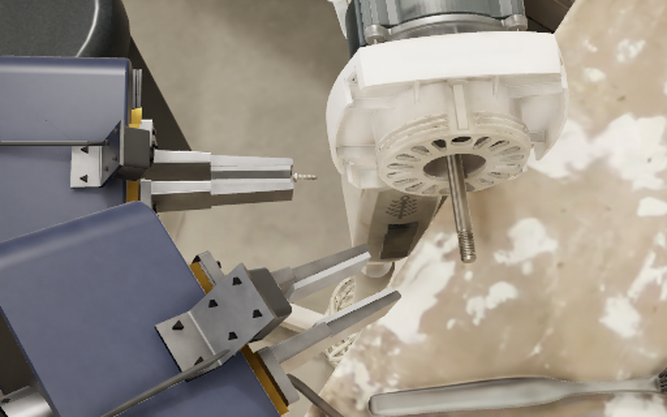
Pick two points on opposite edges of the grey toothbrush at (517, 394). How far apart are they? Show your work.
Real span ≈ 1.7 cm
Opposite edges: (516, 376), (518, 406)
Span in pixels = √((518 − 516)² + (406 − 376)²) = 30 px
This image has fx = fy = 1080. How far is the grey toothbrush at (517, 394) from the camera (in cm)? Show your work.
Distance from the camera = focal length × real span / span in pixels = 1080 × 1.7 / 30 = 61.2 cm
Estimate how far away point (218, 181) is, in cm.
64.3
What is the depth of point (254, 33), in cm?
165.8
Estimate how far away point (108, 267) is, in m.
0.453
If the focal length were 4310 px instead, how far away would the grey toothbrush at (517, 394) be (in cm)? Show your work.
Distance from the camera = focal length × real span / span in pixels = 4310 × 1.7 / 30 = 244.2 cm
